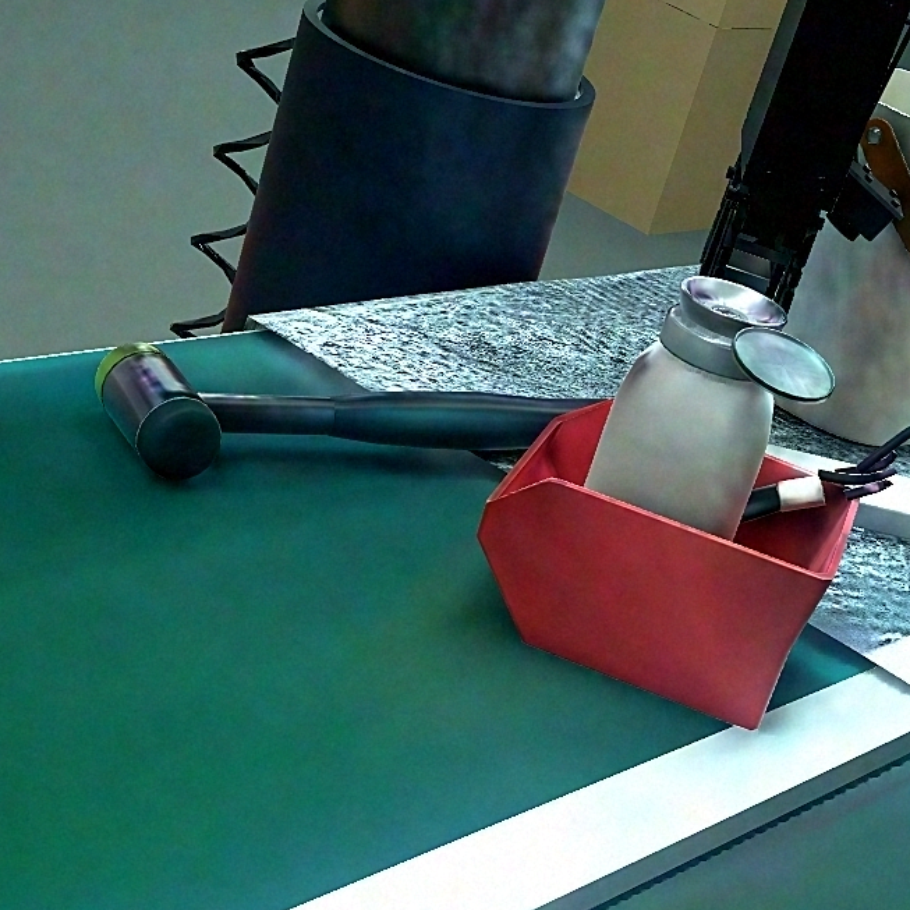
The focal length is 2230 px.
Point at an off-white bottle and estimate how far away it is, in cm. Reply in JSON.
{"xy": [700, 336], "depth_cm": 76.5}
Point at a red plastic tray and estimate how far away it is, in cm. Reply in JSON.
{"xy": [555, 549], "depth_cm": 78.7}
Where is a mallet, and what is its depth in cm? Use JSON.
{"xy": [128, 381], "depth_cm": 84.0}
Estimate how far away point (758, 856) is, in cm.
75.1
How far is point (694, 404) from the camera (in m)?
0.768
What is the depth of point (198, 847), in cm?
63.9
